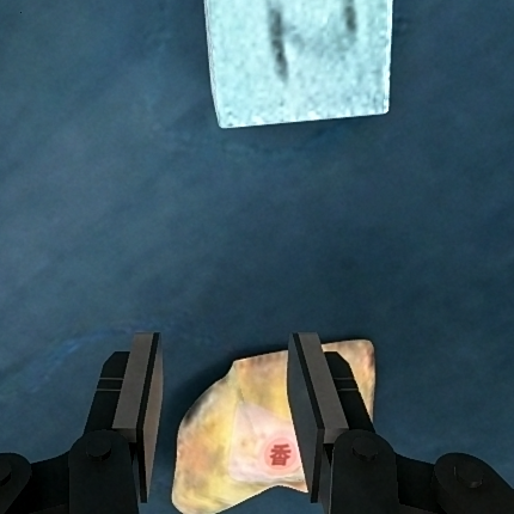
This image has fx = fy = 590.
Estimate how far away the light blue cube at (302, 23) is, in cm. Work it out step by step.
Real size ≈ 6.9 cm
Opposite edges: (206, 32), (391, 15)
Size in pixels = √((391 − 206)² + (32 − 15)²) = 186 px
Depth = focal length × real size ÷ size in pixels = 590 × 6.9 ÷ 186 = 21.9 cm
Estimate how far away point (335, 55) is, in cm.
22.4
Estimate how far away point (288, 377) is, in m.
0.161
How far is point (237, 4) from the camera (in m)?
0.216
